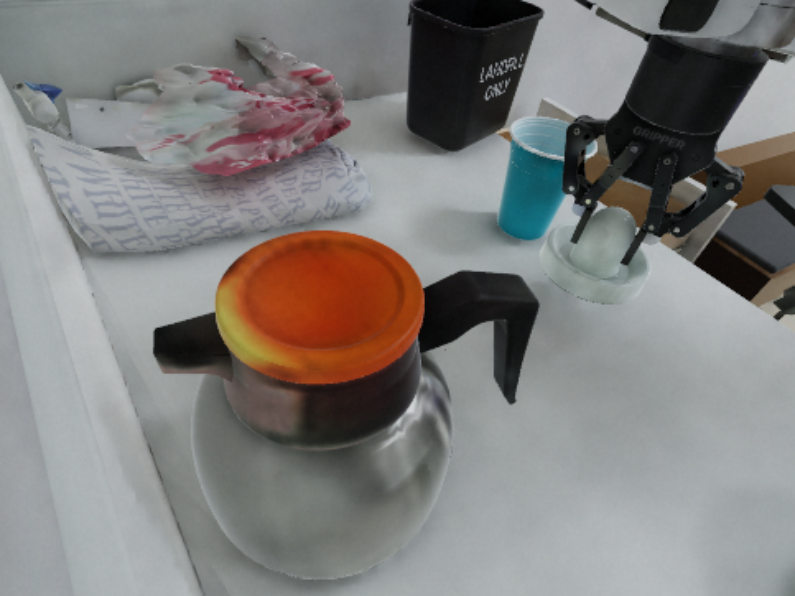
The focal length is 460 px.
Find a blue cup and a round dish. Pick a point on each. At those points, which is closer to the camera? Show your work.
Blue cup: at (535, 208), depth ≈ 52.2 cm
Round dish: at (599, 284), depth ≈ 40.8 cm
Compare the depths: 40.8 < 52.2
Closer to the camera: round dish
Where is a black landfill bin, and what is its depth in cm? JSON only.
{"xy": [479, 74], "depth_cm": 60.6}
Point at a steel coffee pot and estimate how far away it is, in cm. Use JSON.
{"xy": [356, 506], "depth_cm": 22.3}
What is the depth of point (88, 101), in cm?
53.9
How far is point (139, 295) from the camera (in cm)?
43.7
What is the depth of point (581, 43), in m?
1.013
